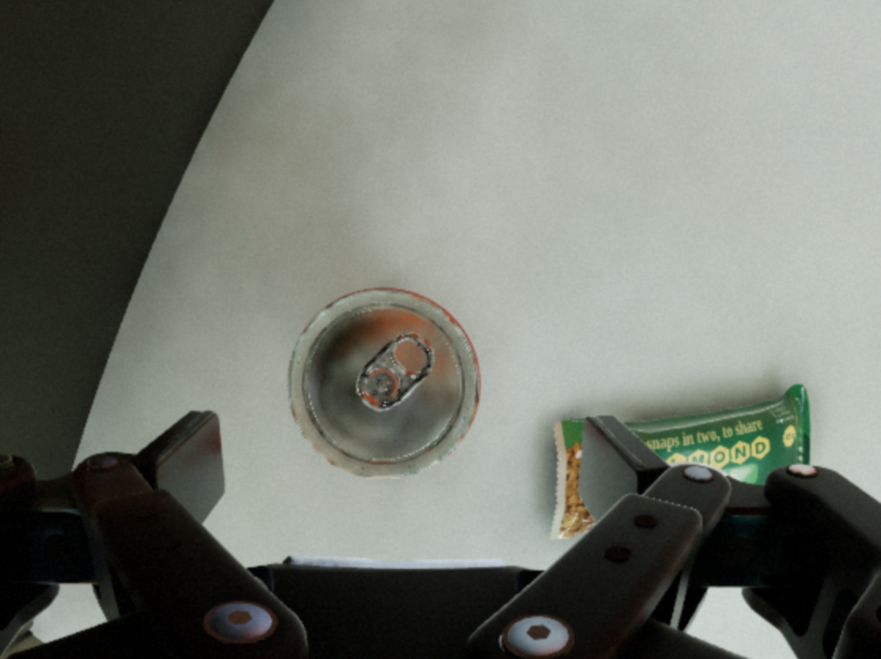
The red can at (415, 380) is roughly 53 millimetres across.
